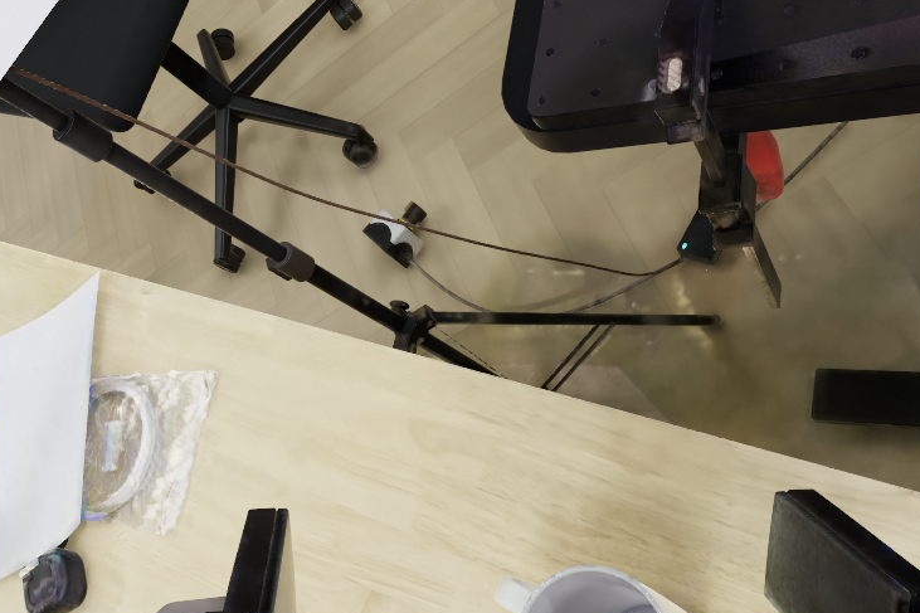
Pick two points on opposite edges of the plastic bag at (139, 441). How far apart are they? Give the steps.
Real size ≈ 15.0 cm
Endpoints: (123, 523), (154, 373)
Apparent size = sqrt((154 - 123)^2 + (523 - 373)^2) = 153 px
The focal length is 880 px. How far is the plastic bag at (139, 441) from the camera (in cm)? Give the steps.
Distance = focal length * real size / apparent size = 880 * 15.0 / 153 = 86.3 cm
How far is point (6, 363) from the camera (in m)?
1.029
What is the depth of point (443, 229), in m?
1.605
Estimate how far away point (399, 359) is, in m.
0.738
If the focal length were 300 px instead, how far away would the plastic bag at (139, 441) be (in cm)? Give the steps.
Distance = focal length * real size / apparent size = 300 * 15.0 / 153 = 29.4 cm
